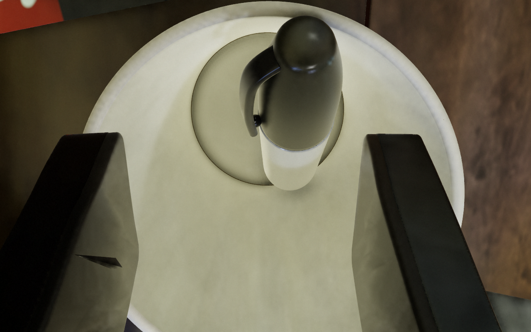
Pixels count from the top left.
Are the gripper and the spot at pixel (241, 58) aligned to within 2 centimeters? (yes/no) no
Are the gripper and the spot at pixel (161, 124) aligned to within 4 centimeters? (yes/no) no
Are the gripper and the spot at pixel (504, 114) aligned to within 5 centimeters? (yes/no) no
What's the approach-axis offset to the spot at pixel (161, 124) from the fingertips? 10.5 centimeters
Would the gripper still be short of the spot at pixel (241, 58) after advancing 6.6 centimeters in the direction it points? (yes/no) yes
